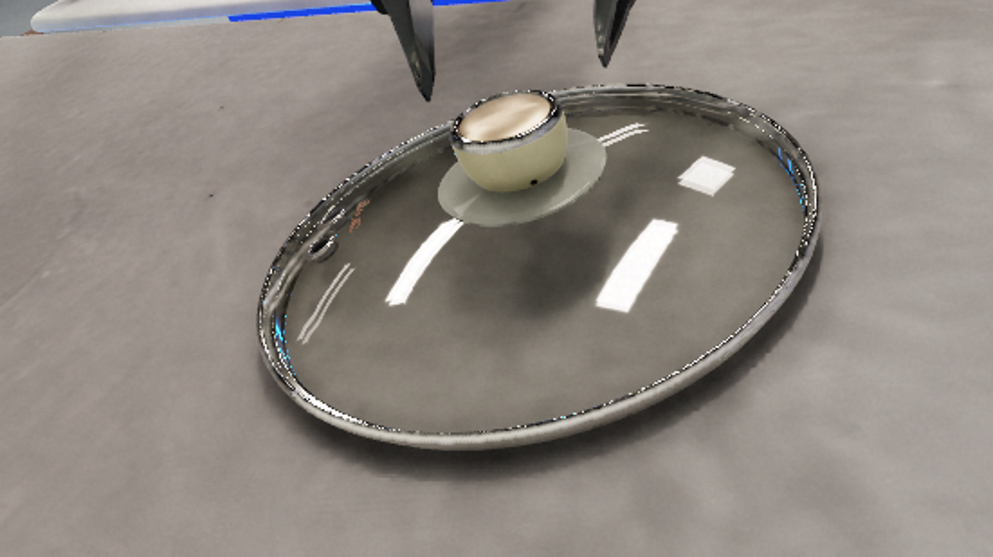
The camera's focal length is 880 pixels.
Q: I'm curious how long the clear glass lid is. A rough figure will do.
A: 9 in
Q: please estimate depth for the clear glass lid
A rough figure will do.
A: 12 in
